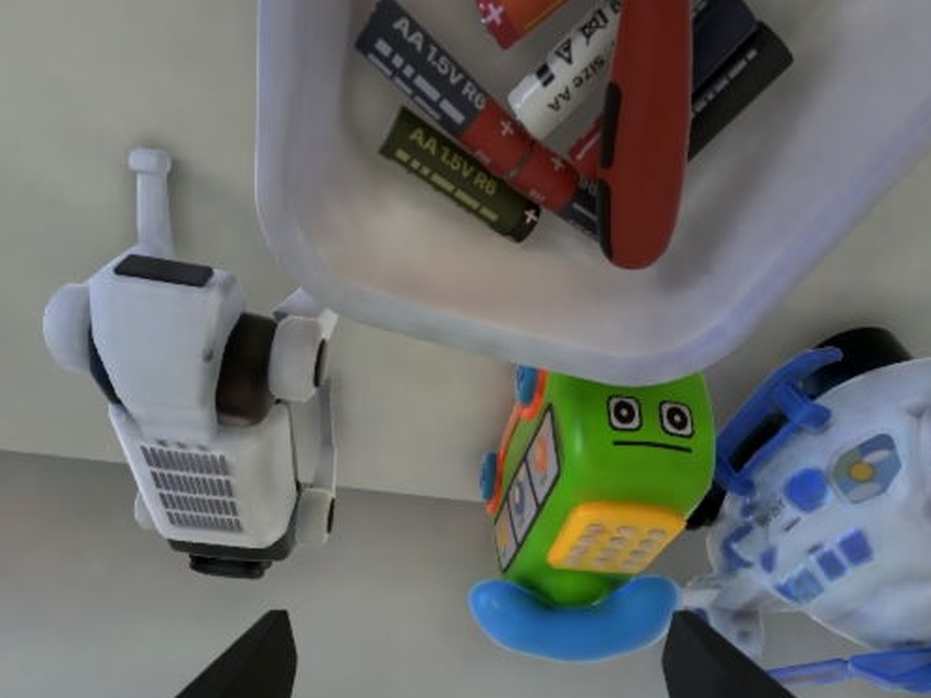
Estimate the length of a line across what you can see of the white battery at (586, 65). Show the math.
Physical span ≈ 1.4 cm
Endpoints: (561, 41), (603, 82)
Span in the image = √((603 - 561)² + (82 - 41)²) = 59 px
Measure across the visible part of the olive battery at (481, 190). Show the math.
Physical span ≈ 4.9 cm
Endpoints: (387, 127), (535, 226)
Span in the image = √((535 - 387)² + (226 - 127)²) = 178 px
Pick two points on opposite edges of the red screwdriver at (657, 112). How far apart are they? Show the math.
Physical span ≈ 2.0 cm
Endpoints: (603, 107), (691, 116)
Span in the image = √((691 - 603)² + (116 - 107)²) = 88 px
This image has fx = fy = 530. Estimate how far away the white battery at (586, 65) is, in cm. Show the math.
Depth = focal length · physical span / span in the image = 530 · 1.4 / 59 = 12.6 cm
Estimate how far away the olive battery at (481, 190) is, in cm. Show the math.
Depth = focal length · physical span / span in the image = 530 · 4.9 / 178 = 14.6 cm
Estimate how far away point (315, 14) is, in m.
0.10
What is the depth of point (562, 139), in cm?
15.4
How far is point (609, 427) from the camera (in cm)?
16.9
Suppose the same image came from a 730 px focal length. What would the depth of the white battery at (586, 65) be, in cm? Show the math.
Depth = focal length · physical span / span in the image = 730 · 1.4 / 59 = 17.3 cm
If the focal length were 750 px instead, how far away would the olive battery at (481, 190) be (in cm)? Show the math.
Depth = focal length · physical span / span in the image = 750 · 4.9 / 178 = 20.6 cm
